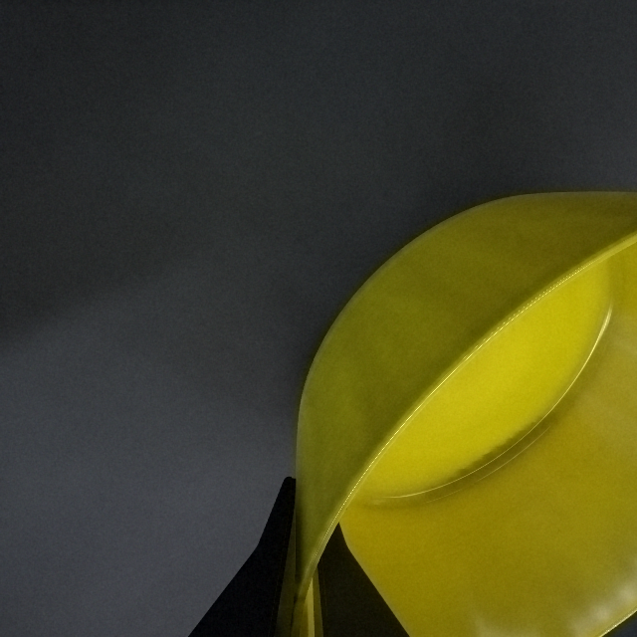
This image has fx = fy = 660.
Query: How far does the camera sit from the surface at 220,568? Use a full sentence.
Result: From the viewpoint of this photo, the surface at 220,568 is 27.5 cm away.
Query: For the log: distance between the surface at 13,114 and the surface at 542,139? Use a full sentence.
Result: A string stretched from the surface at 13,114 to the surface at 542,139 would measure 16.1 cm.
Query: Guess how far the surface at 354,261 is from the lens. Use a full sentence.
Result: The distance from the camera to the surface at 354,261 is 21.8 cm.
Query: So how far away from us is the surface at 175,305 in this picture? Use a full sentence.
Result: The surface at 175,305 lies at roughly 20.1 cm from the camera.
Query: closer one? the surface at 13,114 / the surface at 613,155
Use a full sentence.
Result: Comparing the surface at 13,114 with the surface at 613,155, the nearer to the camera is the surface at 13,114.
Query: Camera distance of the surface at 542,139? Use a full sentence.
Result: In camera coordinates, the surface at 542,139 has a depth of 22.0 cm.
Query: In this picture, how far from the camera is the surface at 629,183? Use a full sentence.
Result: By my estimate, the surface at 629,183 is 24.6 cm from the camera.
